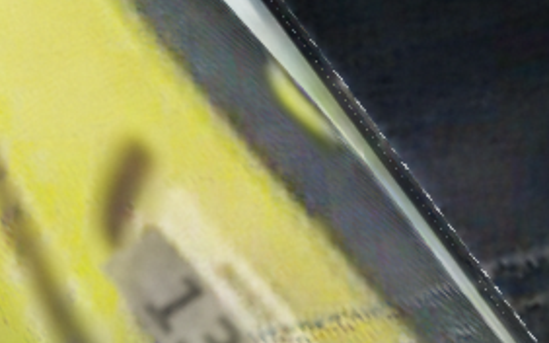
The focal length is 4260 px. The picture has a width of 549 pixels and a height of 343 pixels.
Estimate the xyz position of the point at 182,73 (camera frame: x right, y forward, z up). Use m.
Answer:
(-0.012, 0.566, 0.013)

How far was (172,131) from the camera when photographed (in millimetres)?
562

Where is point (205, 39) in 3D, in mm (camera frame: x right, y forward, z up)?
(-9, 571, 18)

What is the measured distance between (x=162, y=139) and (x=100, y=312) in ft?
0.080

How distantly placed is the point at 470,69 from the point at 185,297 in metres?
0.073

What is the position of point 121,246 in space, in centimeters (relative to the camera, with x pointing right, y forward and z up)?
(-2.0, 55.8, -1.0)

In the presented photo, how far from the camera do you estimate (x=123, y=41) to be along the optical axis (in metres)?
0.566

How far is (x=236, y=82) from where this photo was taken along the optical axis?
56.9 cm

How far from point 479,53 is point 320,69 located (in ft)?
0.136

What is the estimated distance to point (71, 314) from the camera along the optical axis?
560 mm

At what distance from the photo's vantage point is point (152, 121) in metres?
0.562

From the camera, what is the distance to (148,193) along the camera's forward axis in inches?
22.02

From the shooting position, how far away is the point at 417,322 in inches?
21.94

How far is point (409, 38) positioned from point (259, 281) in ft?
0.220

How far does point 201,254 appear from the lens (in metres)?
0.557

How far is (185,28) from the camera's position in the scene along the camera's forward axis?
0.571 meters

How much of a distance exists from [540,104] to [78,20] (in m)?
0.076
